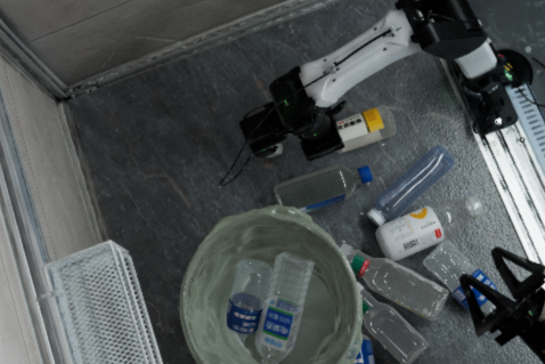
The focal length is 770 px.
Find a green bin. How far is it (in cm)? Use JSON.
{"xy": [315, 339], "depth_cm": 138.8}
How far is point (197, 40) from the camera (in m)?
1.609
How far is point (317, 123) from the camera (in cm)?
123.5
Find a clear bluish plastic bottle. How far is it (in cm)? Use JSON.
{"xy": [403, 192], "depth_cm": 138.1}
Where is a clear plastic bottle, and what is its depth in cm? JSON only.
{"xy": [244, 320], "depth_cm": 133.8}
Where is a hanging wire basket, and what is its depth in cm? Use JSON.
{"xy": [102, 256], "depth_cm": 109.5}
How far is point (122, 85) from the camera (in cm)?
155.7
